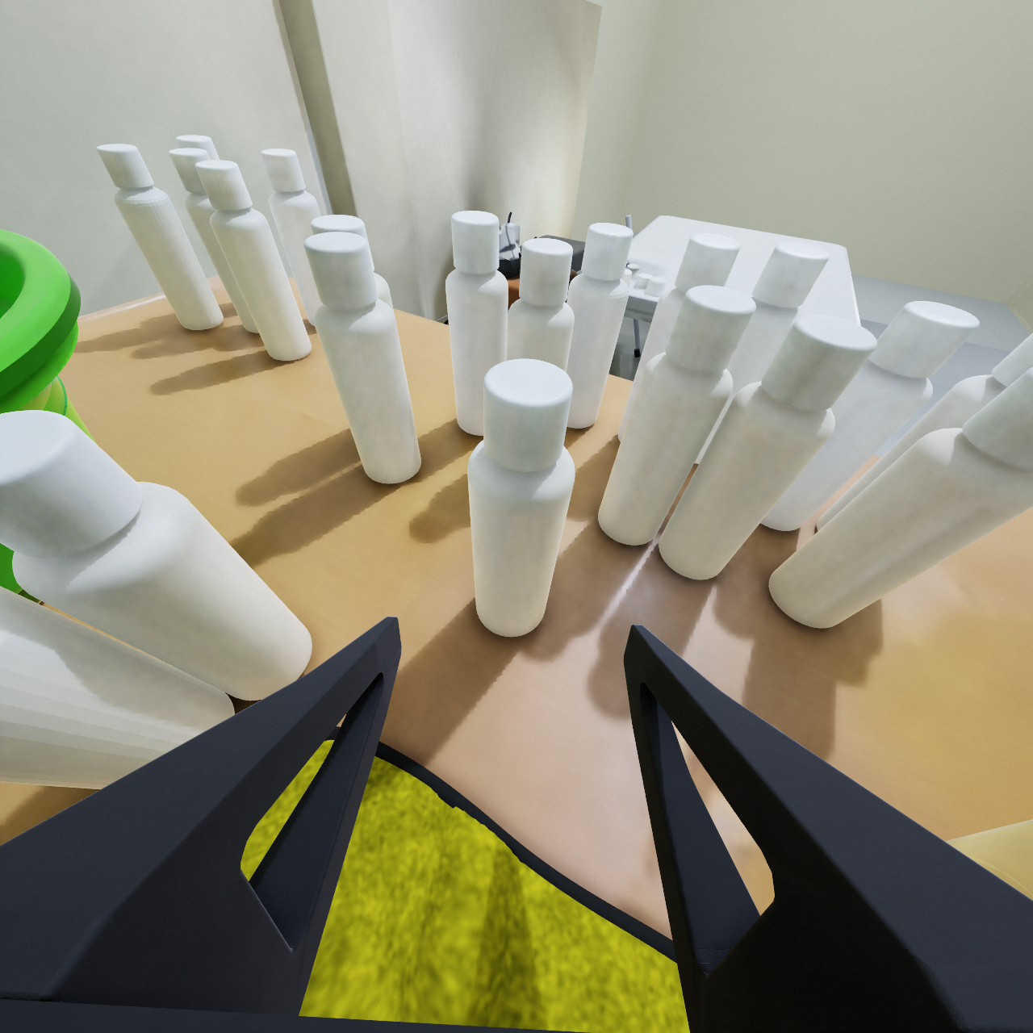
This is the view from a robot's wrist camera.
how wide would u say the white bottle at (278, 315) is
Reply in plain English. Maybe 3.8 centimeters.
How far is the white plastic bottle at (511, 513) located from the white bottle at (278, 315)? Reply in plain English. The distance is about 32.8 centimeters.
